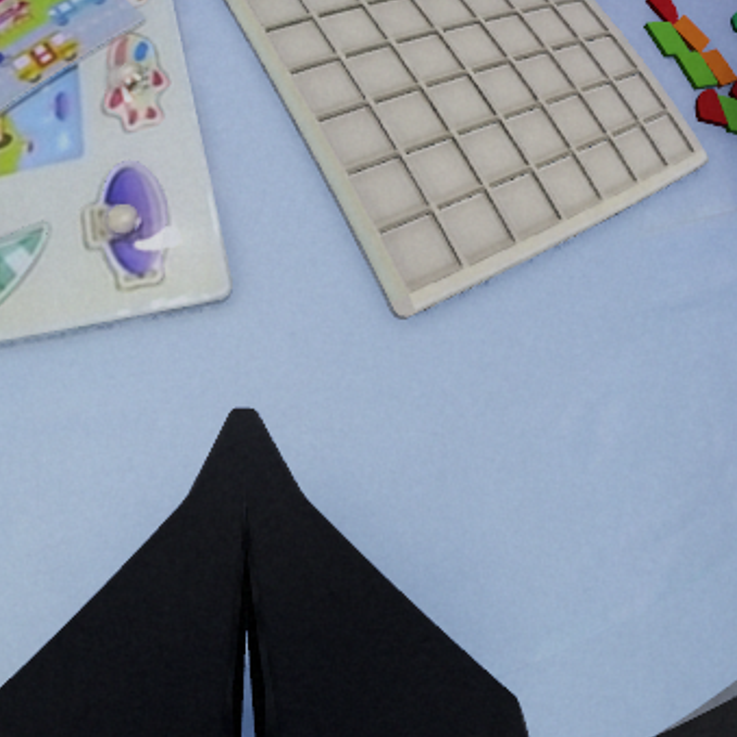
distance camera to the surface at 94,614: 1.8in.
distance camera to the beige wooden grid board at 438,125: 9.7in.
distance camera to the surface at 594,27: 11.3in.
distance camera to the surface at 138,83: 8.5in.
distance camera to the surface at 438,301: 9.0in.
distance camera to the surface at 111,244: 8.0in.
